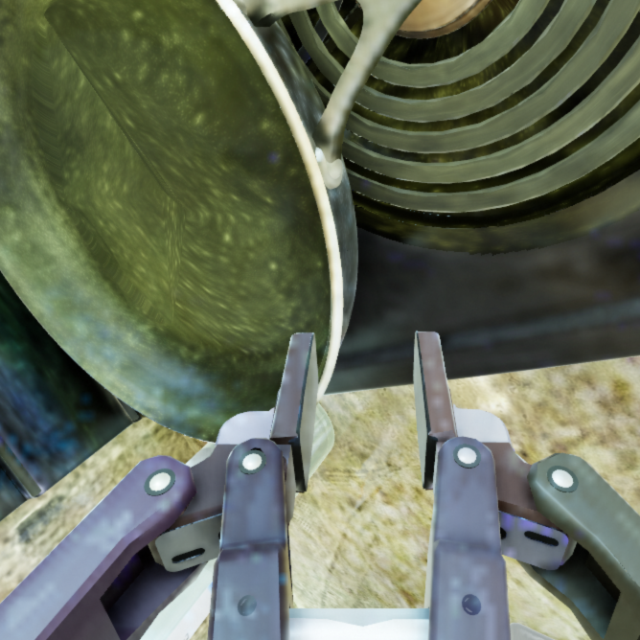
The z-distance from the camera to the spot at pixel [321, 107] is 6.4 in.
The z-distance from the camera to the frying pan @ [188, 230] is 10.5 in.
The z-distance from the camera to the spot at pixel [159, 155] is 9.8 in.
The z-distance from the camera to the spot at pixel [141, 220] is 11.3 in.
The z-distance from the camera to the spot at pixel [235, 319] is 11.3 in.
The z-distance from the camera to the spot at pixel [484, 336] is 8.1 in.
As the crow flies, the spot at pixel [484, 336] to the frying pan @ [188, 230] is 6.5 in.
